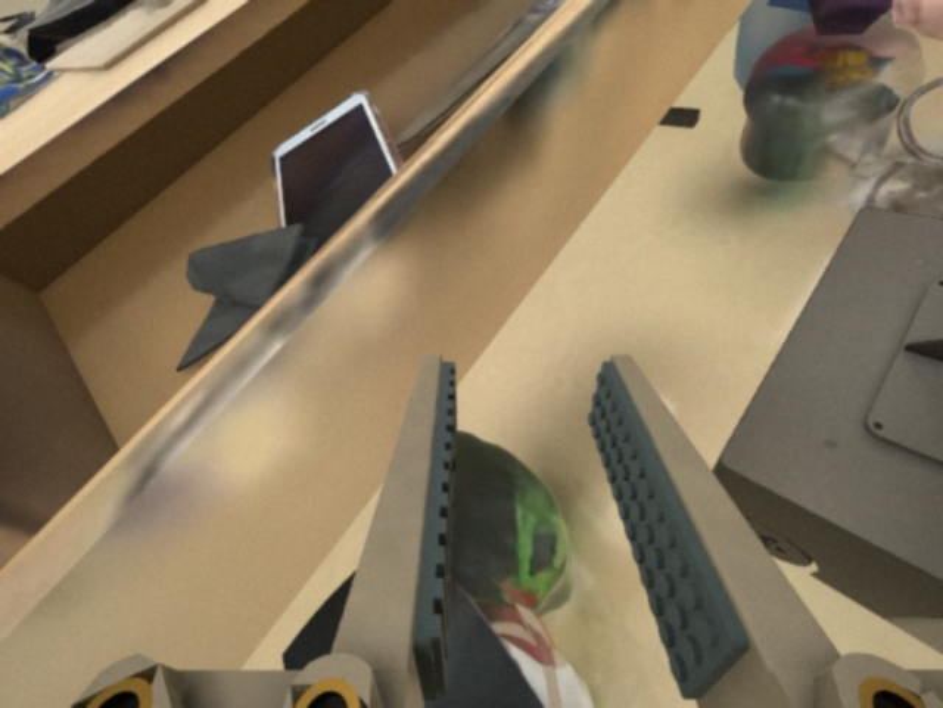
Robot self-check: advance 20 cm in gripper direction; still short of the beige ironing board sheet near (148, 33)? yes
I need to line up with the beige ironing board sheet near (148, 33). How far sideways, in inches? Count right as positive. -10.1
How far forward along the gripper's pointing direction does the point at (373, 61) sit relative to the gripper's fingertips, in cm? 38.9
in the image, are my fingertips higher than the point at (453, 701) yes
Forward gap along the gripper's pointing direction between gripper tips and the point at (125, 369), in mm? 114
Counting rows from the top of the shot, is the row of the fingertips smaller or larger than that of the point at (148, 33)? larger
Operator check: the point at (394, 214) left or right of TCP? left
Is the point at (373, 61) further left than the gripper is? yes
